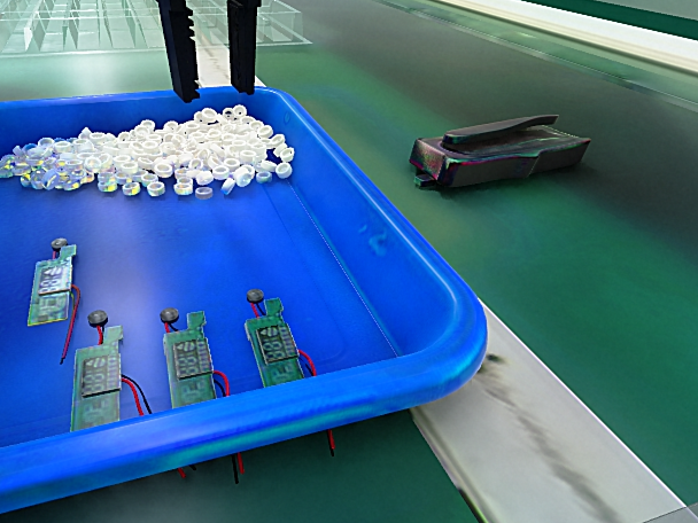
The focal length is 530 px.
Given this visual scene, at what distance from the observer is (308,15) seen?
744 mm

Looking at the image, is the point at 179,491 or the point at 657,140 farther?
the point at 657,140

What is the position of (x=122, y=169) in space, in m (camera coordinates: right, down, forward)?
(-0.111, -0.045, 0.253)

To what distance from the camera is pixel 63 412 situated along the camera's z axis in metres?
0.143

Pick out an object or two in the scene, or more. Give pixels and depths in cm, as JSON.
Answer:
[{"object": "dark elongated block", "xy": [451, 157], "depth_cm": 27.7}]

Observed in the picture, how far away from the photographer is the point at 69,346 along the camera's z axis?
16.4 centimetres

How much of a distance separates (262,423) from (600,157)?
0.309 meters

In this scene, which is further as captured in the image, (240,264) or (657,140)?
(657,140)

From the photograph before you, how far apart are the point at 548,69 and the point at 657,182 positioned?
0.871 ft

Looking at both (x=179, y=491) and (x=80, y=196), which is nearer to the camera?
(x=179, y=491)

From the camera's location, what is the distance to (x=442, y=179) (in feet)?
0.924

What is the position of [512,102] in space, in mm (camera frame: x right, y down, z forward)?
(133, -130, 438)

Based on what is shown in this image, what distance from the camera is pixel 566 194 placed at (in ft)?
0.979

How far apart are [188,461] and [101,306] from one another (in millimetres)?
89

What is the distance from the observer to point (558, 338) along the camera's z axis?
0.646 feet

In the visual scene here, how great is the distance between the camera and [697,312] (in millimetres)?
216

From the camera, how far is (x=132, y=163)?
25.8cm

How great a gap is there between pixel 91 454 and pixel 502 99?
0.421 meters
